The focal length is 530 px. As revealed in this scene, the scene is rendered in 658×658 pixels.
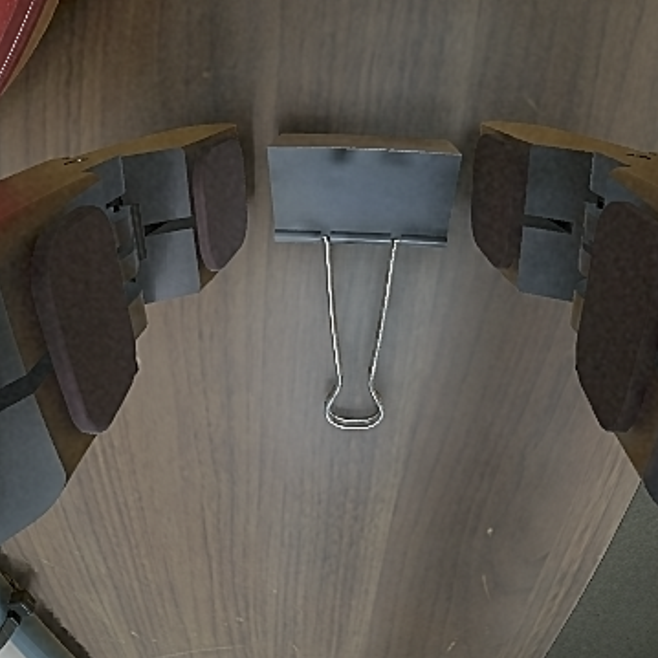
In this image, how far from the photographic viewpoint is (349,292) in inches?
6.83

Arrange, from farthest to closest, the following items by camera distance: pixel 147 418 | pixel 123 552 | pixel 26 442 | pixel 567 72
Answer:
pixel 123 552
pixel 147 418
pixel 567 72
pixel 26 442

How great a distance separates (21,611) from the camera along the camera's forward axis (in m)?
0.225

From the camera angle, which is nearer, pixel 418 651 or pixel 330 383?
pixel 330 383

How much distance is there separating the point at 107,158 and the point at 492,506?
19.1cm

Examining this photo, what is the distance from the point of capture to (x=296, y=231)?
0.505 feet

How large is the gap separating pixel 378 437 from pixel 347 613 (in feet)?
0.360

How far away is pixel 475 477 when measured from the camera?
0.657 feet

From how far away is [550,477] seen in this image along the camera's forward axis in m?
0.199

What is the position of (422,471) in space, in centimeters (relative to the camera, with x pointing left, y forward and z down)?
(-3.6, 20.0, 5.6)

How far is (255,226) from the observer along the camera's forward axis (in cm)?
16.7

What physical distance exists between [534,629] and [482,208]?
0.775 ft

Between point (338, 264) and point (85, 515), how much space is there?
6.66 inches

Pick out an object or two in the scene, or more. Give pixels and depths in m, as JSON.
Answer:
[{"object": "clip", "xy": [319, 182], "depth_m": 0.141}]

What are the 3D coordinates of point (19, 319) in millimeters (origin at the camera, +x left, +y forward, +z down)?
(35, 54, -1)

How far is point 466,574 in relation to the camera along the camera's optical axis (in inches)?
8.79

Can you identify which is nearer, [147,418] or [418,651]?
[147,418]

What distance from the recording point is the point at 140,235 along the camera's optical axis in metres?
0.107
